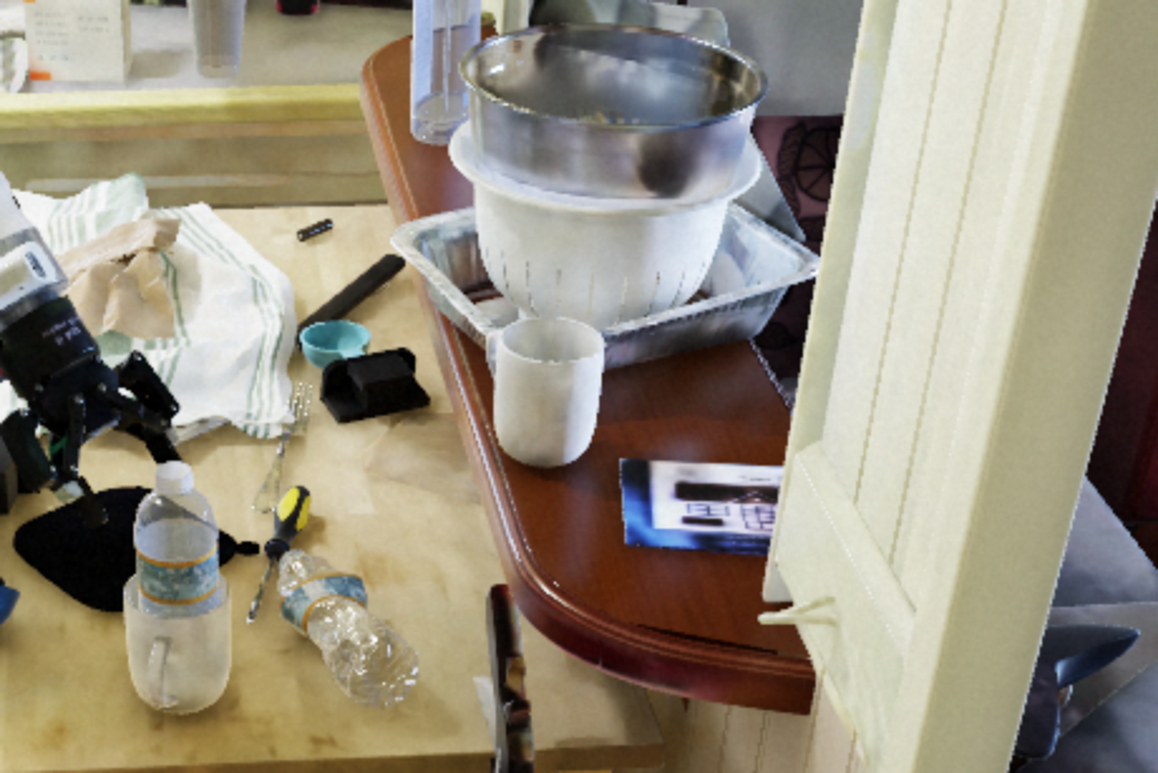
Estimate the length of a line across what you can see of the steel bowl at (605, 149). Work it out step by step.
Physical size ≈ 23.1 cm
Opposite edges: (468, 115), (752, 115)
Size in the image = 752 − 468 = 284 px
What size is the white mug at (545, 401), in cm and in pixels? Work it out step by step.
Physical size ≈ 12.2 cm
Opposite edges: (545, 317), (545, 468)
Size in the image = 468 − 317 = 151 px
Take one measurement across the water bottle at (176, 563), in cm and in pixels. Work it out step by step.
Physical size ≈ 9.6 cm
Opposite edges: (176, 496), (176, 616)
Size in the image = 616 − 496 = 120 px
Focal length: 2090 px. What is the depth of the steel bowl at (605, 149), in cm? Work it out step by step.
Depth = focal length × physical size / size in the image = 2090 × 23.1 / 284 = 170.0 cm
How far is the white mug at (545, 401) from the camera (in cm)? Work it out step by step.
Depth = focal length × physical size / size in the image = 2090 × 12.2 / 151 = 168.9 cm
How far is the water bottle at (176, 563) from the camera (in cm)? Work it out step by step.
Depth = focal length × physical size / size in the image = 2090 × 9.6 / 120 = 167.2 cm
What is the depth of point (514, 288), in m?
1.801
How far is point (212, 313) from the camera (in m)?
2.240
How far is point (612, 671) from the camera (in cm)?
150.0
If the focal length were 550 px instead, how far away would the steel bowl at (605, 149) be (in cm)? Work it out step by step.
Depth = focal length × physical size / size in the image = 550 × 23.1 / 284 = 44.7 cm
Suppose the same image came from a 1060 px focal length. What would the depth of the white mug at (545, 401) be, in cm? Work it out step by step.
Depth = focal length × physical size / size in the image = 1060 × 12.2 / 151 = 85.6 cm
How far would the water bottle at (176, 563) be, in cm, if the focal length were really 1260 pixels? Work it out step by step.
Depth = focal length × physical size / size in the image = 1260 × 9.6 / 120 = 100.8 cm
